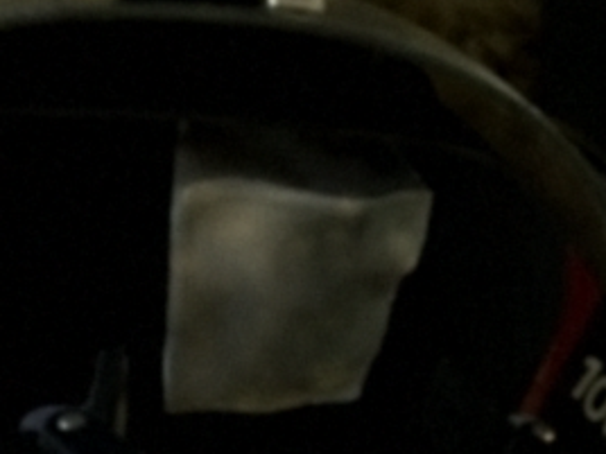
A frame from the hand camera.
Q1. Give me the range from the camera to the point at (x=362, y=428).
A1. 293 mm

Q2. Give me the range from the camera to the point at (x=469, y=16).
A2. 262 mm

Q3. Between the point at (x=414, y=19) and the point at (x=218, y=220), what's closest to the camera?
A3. The point at (x=218, y=220)

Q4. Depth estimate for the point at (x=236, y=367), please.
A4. 171 mm

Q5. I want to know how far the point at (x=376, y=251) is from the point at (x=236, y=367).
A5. 51 mm

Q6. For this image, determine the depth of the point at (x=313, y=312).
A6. 172 mm

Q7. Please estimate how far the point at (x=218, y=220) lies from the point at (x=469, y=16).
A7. 174 mm

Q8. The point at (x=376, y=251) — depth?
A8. 172 mm

